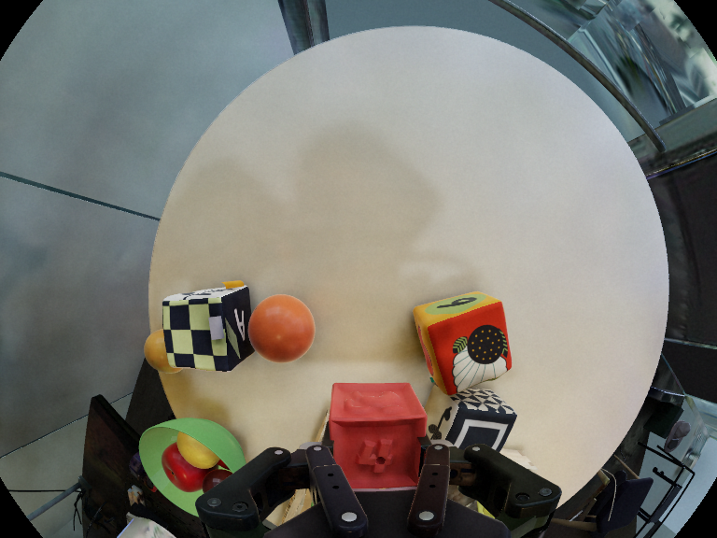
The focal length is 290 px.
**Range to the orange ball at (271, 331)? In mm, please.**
249

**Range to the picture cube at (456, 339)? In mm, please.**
239

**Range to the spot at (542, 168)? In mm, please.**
326

